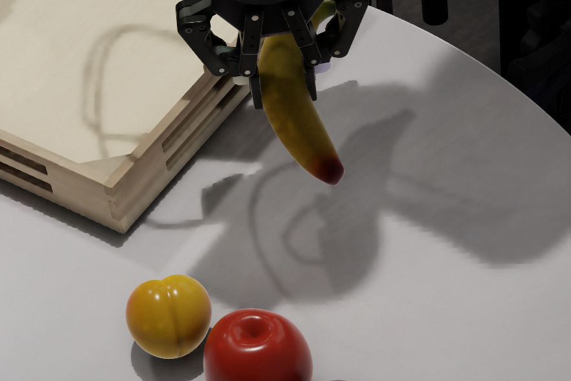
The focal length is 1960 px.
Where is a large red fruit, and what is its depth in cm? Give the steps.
Position in the image: (266, 368)
Edge pixels: (203, 365), (313, 365)
Apparent size = 313 - 203 = 110 px
Real size ≈ 7.5 cm
Distance = focal length × real size / apparent size = 1960 × 7.5 / 110 = 133.6 cm
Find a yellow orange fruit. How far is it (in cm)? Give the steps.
Position in the image: (172, 321)
Edge pixels: (128, 327), (211, 307)
Apparent size = √((211 - 128)² + (327 - 307)²) = 85 px
Real size ≈ 6.0 cm
Distance = focal length × real size / apparent size = 1960 × 6.0 / 85 = 138.4 cm
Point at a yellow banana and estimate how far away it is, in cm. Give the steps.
Position in the image: (300, 120)
Edge pixels: (269, 122), (314, 106)
Apparent size = √((314 - 269)² + (122 - 106)²) = 48 px
Real size ≈ 3.5 cm
Distance = focal length × real size / apparent size = 1960 × 3.5 / 48 = 142.9 cm
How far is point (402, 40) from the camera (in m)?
1.577
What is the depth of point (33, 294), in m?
1.449
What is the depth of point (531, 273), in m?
1.403
